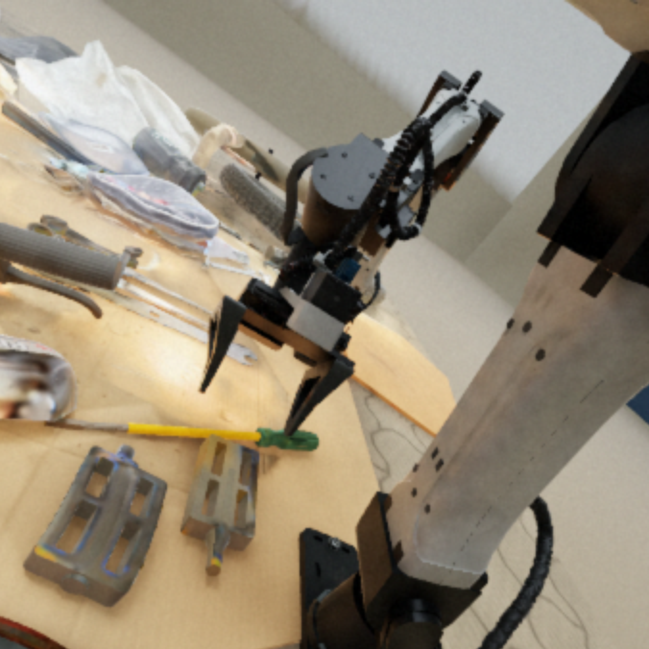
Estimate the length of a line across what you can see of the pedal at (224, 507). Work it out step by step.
Actual size: about 6.2 cm
Edges: (188, 499), (255, 515)
Size in the image = sqrt((255 - 188)^2 + (515 - 499)^2) = 69 px
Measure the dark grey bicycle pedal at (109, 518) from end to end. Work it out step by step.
Actual size: about 10.2 cm
Edges: (67, 591), (139, 468)
Size in the image = sqrt((139 - 67)^2 + (591 - 468)^2) = 143 px
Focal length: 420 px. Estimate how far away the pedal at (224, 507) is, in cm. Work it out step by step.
Distance from the camera = focal length * actual size / size in the image = 420 * 6.2 / 69 = 37.7 cm
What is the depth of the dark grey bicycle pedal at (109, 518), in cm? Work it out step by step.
Distance from the camera = focal length * actual size / size in the image = 420 * 10.2 / 143 = 30.0 cm
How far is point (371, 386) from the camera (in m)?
0.827
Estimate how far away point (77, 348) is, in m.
0.456
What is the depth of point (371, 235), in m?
0.410
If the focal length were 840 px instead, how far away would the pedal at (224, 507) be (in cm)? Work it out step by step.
Distance from the camera = focal length * actual size / size in the image = 840 * 6.2 / 69 = 75.5 cm
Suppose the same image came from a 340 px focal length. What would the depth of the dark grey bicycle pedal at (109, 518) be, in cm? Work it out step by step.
Distance from the camera = focal length * actual size / size in the image = 340 * 10.2 / 143 = 24.3 cm
